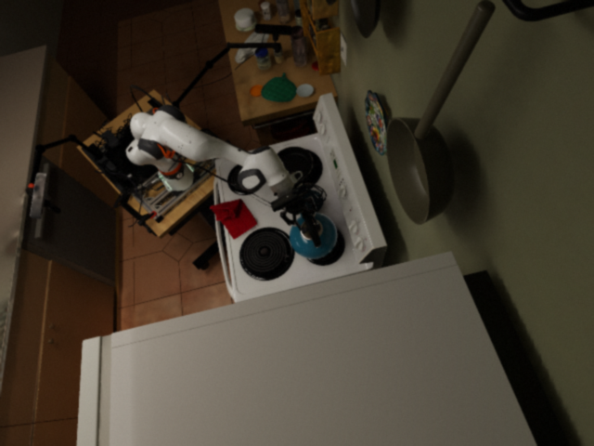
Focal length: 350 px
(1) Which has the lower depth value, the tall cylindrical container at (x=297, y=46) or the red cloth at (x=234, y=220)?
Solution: red cloth
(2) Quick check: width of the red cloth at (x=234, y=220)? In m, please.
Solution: 0.13
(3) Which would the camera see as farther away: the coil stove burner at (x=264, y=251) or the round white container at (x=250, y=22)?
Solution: round white container
